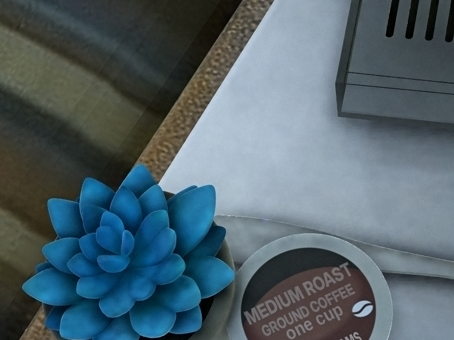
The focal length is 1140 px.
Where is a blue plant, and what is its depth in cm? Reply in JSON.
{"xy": [122, 293], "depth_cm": 32.6}
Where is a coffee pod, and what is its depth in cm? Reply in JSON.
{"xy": [292, 297], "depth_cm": 34.3}
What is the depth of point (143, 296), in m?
0.32
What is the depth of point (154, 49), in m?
0.51
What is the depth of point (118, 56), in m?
0.50
